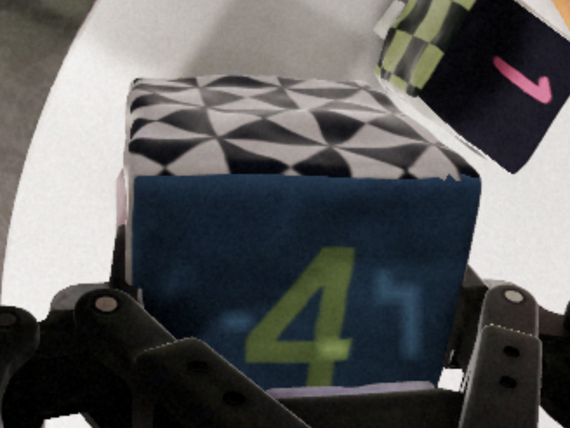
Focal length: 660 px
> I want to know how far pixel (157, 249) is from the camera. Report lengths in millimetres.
124 mm
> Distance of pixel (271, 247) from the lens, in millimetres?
129 mm
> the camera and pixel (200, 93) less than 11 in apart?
yes
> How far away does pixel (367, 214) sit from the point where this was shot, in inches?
5.1 in
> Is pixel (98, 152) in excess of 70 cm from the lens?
no
